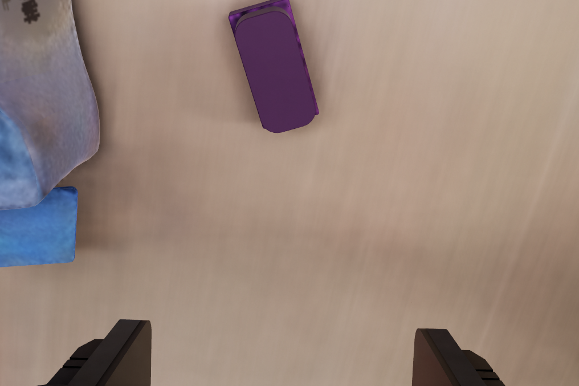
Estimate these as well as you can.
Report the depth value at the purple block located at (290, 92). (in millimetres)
Looks like 305 millimetres.
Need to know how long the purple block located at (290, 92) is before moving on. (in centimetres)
Roughly 6.5 centimetres.
